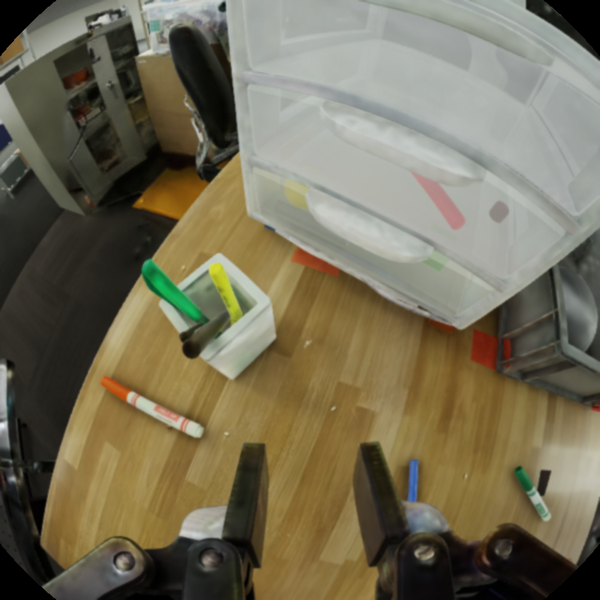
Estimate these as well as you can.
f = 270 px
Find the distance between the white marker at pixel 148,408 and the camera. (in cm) 23.0
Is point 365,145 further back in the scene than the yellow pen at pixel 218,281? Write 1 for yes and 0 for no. 0
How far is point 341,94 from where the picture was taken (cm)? 12.4
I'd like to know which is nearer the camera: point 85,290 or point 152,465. point 152,465
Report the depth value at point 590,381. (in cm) 19.7
